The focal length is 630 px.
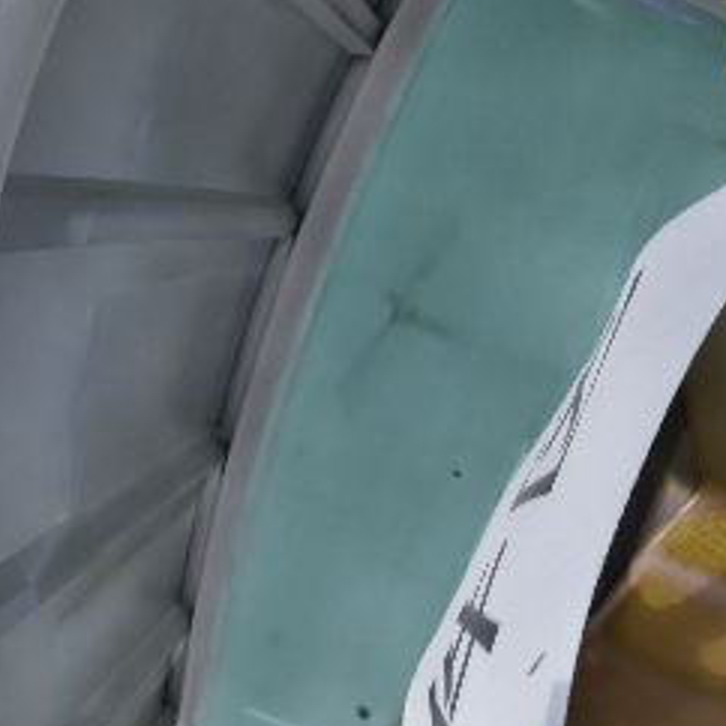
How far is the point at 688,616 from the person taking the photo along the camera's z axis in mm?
93

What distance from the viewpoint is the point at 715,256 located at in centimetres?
13.1

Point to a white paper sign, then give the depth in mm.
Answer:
[670, 295], 139 mm

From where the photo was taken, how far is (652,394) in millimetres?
115

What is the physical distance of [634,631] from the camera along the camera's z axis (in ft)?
0.324

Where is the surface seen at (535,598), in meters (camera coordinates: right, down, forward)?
(0.038, 0.054, 0.134)

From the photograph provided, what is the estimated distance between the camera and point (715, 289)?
11.8 centimetres

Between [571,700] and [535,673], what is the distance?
0.011 meters

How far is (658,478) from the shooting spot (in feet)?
0.332

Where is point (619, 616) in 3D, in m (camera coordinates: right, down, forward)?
(0.044, 0.045, 0.099)

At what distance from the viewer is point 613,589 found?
0.097m

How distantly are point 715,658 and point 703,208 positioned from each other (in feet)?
0.403

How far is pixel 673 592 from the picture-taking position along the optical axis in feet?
0.303
